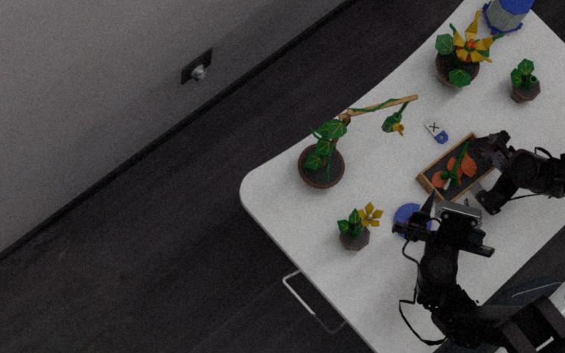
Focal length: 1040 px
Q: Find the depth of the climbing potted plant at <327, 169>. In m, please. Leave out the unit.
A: 1.81
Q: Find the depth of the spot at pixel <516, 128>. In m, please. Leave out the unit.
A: 2.02
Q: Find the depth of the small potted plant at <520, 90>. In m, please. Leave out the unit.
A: 2.00
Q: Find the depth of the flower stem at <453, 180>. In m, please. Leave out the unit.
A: 1.95
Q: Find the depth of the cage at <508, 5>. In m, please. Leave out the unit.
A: 1.99
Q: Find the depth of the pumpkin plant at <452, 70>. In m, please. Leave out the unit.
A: 1.96
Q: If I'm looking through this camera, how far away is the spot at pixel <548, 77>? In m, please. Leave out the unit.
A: 2.07
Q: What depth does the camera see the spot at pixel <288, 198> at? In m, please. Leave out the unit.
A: 1.92
